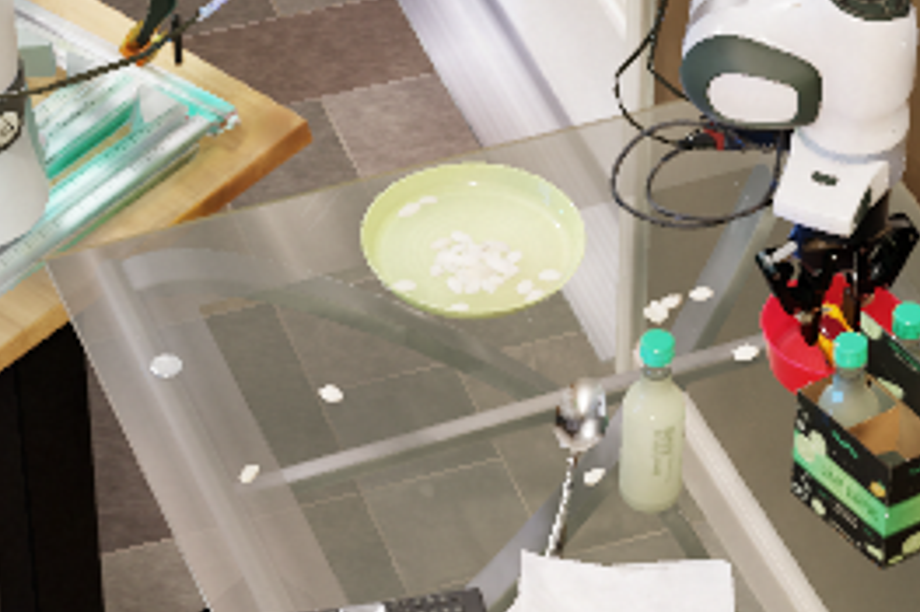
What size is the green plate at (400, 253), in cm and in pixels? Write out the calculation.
Real size ≈ 18.5 cm
Edges: (360, 241), (583, 241)
Size in pixels = 583 − 360 = 223 px
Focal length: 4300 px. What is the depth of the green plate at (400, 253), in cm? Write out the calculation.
Distance from the camera = focal length × real size ÷ size in pixels = 4300 × 18.5 ÷ 223 = 356.7 cm
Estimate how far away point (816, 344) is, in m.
3.471
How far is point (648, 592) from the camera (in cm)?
329.7
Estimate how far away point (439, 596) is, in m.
3.254
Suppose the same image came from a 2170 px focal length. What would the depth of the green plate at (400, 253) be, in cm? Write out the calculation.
Distance from the camera = focal length × real size ÷ size in pixels = 2170 × 18.5 ÷ 223 = 180.0 cm
